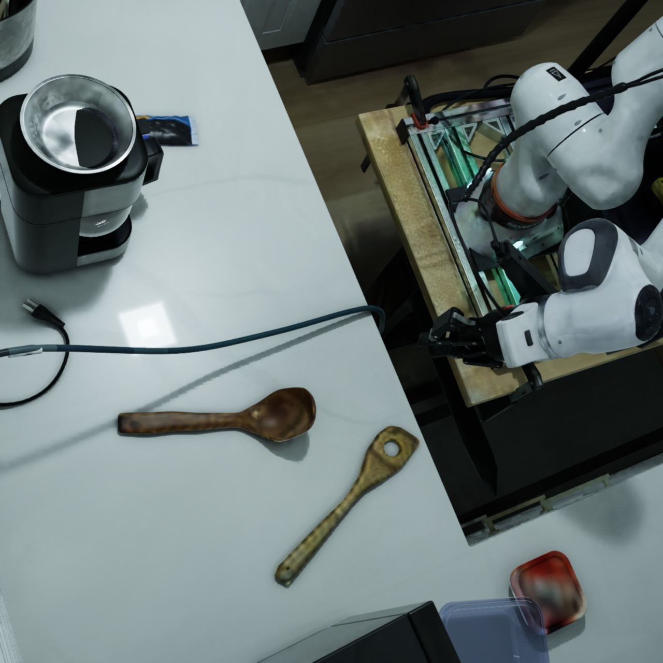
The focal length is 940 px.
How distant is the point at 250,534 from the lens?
1.313 m

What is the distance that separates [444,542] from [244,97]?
2.556 feet

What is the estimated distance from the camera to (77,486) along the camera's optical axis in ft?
4.163

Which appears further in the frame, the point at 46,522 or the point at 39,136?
the point at 46,522

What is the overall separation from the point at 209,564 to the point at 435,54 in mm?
2021

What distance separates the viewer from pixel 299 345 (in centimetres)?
142.7

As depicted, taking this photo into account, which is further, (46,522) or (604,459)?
(604,459)

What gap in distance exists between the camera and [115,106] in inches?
45.80

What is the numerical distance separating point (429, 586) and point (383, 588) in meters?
0.072

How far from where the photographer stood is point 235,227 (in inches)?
57.57

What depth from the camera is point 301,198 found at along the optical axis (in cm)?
151.2

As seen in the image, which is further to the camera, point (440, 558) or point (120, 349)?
point (440, 558)

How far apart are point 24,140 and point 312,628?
0.745 metres

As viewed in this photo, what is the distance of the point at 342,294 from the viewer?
1.477 metres

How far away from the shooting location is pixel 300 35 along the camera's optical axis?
254.4cm

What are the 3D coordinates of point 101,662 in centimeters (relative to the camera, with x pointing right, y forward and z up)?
(-29.5, 120.6, -42.5)

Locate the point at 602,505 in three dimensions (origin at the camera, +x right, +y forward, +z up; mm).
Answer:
(429, 1485, -275)
